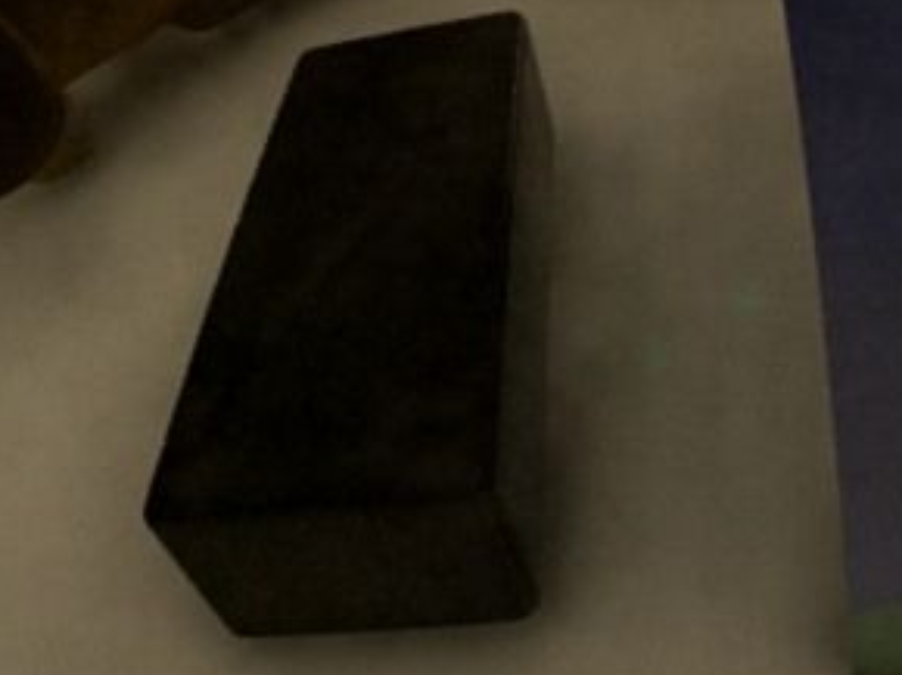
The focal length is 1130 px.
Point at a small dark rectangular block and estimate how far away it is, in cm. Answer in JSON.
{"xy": [387, 384], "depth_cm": 15.2}
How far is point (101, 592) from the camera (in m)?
0.172
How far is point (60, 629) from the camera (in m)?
0.168
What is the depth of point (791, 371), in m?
0.181
